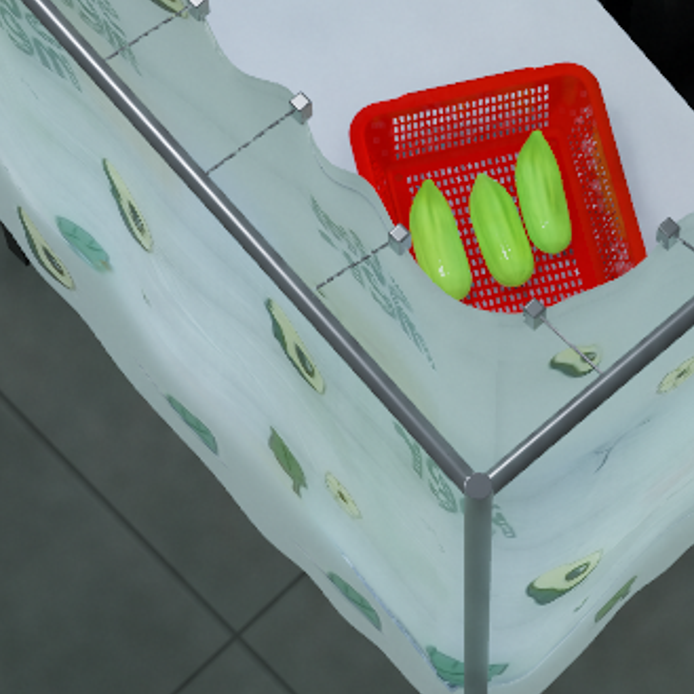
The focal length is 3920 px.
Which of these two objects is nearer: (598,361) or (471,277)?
(598,361)

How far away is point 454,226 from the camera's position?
4117 mm

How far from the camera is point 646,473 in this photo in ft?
11.979

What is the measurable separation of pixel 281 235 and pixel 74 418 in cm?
139.1

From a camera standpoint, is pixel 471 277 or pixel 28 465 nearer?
pixel 471 277

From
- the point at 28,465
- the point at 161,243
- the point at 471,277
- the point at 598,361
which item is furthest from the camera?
the point at 28,465

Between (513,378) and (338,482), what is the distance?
68.6cm

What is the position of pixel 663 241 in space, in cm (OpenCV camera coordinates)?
(25.0, -8.3, 309.2)

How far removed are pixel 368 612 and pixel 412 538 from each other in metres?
0.360

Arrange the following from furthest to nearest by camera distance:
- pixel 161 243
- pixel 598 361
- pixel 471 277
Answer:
pixel 471 277 > pixel 161 243 > pixel 598 361

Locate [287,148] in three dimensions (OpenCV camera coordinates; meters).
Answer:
(-0.050, -0.167, 3.295)

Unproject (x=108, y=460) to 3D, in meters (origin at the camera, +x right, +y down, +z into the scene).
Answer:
(-0.295, 0.141, 4.861)

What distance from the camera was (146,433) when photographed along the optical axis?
4871 mm

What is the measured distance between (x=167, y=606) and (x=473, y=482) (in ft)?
6.123

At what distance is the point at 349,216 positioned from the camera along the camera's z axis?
3259 millimetres

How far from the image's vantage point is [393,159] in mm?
4167

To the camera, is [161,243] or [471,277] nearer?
[161,243]

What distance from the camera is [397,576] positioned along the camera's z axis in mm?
3904

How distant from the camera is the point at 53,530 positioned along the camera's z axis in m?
4.834

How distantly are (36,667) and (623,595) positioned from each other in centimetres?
90.3

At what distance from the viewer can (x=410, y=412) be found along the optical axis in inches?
118.23

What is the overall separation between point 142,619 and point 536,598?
1114mm

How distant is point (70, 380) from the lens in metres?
4.896
